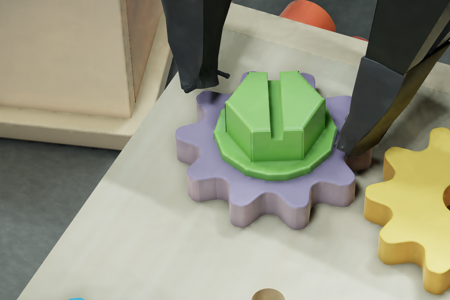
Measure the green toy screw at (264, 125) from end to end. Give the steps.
Real span: about 3.3 cm
Edges: (215, 127), (334, 124)
Apparent span = sqrt((334 - 215)^2 + (127 - 124)^2) = 119 px
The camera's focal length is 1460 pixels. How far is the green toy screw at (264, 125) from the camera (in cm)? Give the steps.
Depth = focal length * real span / apparent span = 1460 * 3.3 / 119 = 40.5 cm
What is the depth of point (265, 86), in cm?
39.8
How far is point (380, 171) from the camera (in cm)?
40.8
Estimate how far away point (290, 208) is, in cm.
38.7
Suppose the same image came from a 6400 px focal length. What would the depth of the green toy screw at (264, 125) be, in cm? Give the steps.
Depth = focal length * real span / apparent span = 6400 * 3.3 / 119 = 177.5 cm
